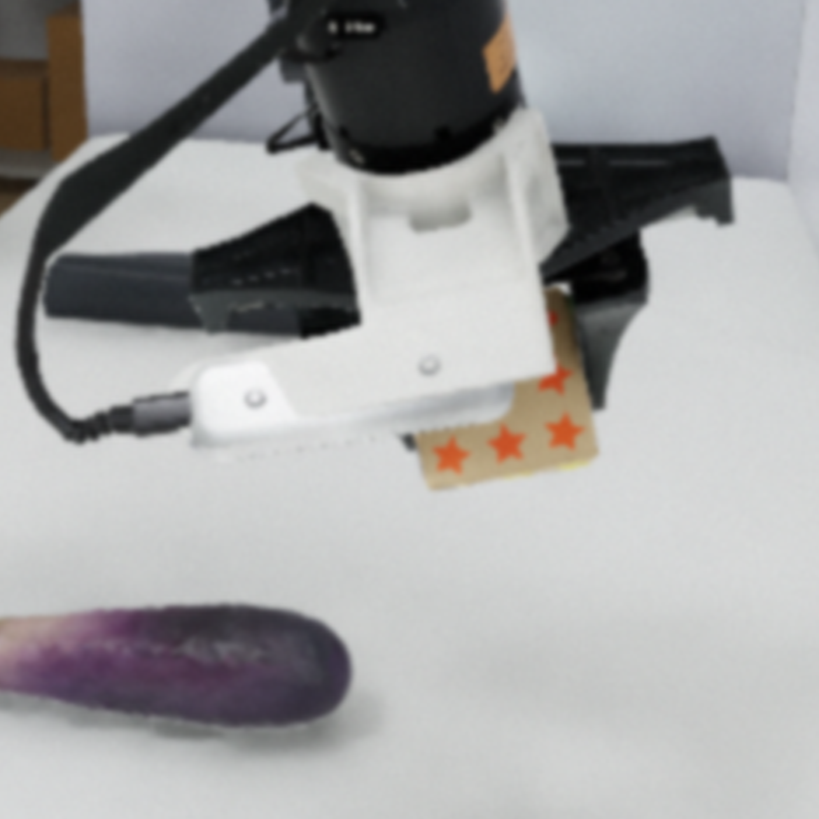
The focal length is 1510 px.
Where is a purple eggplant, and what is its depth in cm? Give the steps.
Position in the image: (152, 670)
Edge pixels: (143, 609), (143, 716)
Apparent size = 716 - 609 = 107 px
Physical size ≈ 3.8 cm
Distance = focal length * physical size / apparent size = 1510 * 3.8 / 107 = 53.6 cm
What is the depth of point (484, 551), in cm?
69.9
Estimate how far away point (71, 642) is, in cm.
56.4
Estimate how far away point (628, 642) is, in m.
0.63
